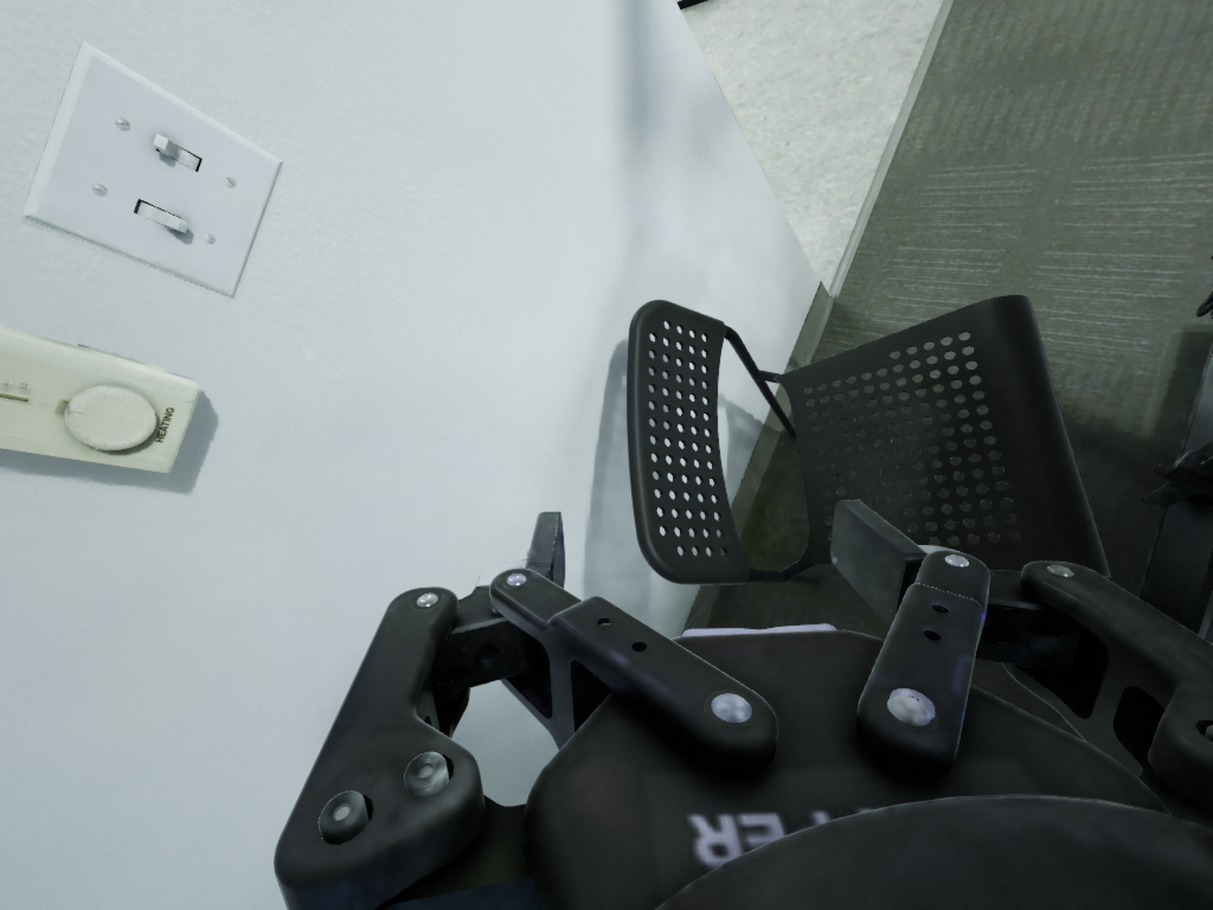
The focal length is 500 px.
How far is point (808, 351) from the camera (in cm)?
128.5
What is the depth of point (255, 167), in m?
0.384
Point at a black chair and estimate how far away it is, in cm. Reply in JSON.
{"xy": [1024, 416], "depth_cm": 67.3}
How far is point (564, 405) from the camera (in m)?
0.708
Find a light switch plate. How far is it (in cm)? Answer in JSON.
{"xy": [94, 140], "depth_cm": 32.3}
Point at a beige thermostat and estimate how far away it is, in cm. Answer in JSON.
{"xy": [24, 375], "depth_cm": 30.7}
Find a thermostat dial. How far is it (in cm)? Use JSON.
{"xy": [129, 411], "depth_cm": 34.1}
